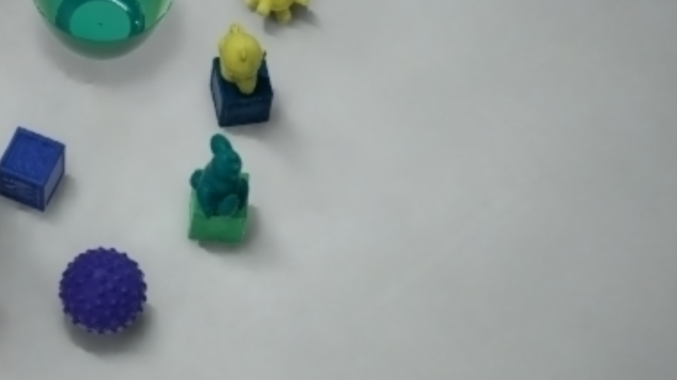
Question: 300cm: is the blue block at 20,179 farther than that from the camera? Write 1 for yes and 0 for no.
Answer: 0

Question: 100cm: is the spot at 568,36 farther than that from the camera? Write 1 for yes and 0 for no.
Answer: 1

Question: 300cm: is the purple spiky ball at 111,279 farther than that from the camera? Write 1 for yes and 0 for no.
Answer: 0

Question: 140cm: is the yellow animal toy at 233,56 farther than that from the camera? Write 1 for yes and 0 for no.
Answer: 1

Question: 600cm: is the spot at 645,170 farther than that from the camera? Write 1 for yes and 0 for no.
Answer: 0

Question: 440cm: is the spot at 526,213 farther than that from the camera? Write 1 for yes and 0 for no.
Answer: 0

Question: Tell me how far it is between the blue block at 20,179 and the purple spiky ball at 111,279. A rough figure will do.
Answer: 16cm.

Question: Report the point-to-point distance between the spot at 568,36 and the yellow animal toy at 233,56. A rough figure will do.
Answer: 42cm.

